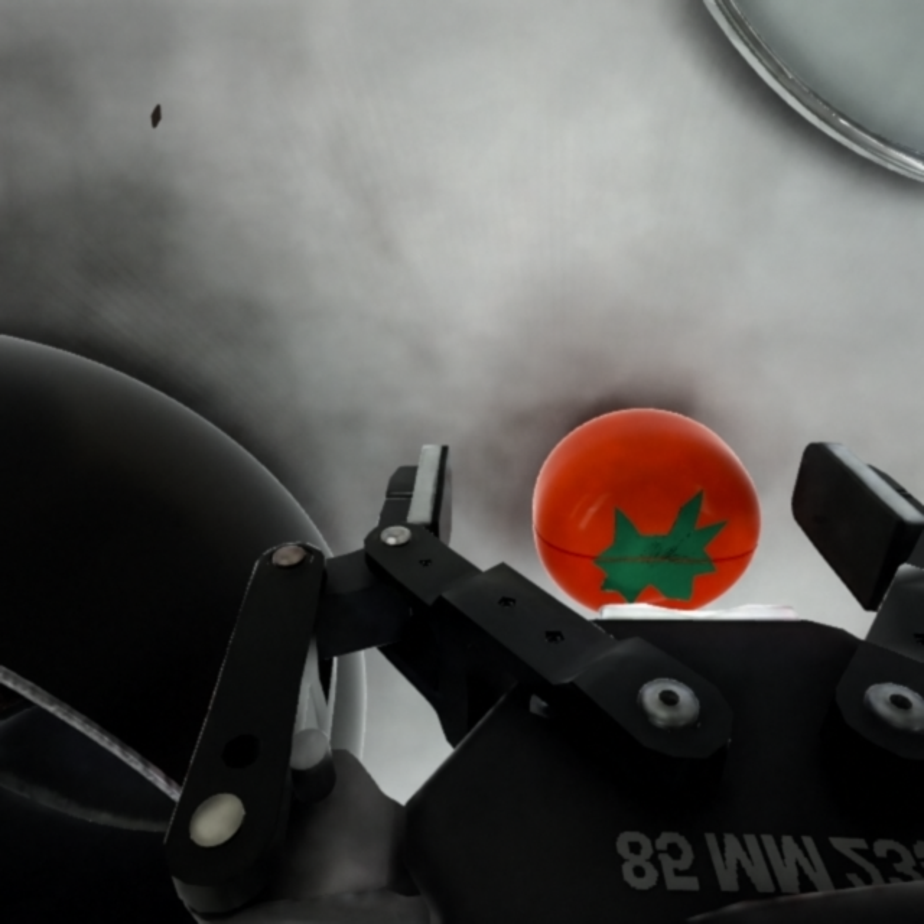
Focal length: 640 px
Prompt: Looking down from my wrist, is point (249, 75) off to my left?
Response: yes

Prompt: does point (433, 184) fall within 20 cm of gripper tips
Response: yes

Prompt: how far to point (750, 227) from the fingertips
Response: About 6.6 cm.

Prompt: how far till the fingertips are even with point (249, 75)
Response: 2.2 cm in the pointing direction.

Prompt: According to the camera on the gripper, do we move up or down to point at point (249, 75)?
Response: Head up to aim at point (249, 75).

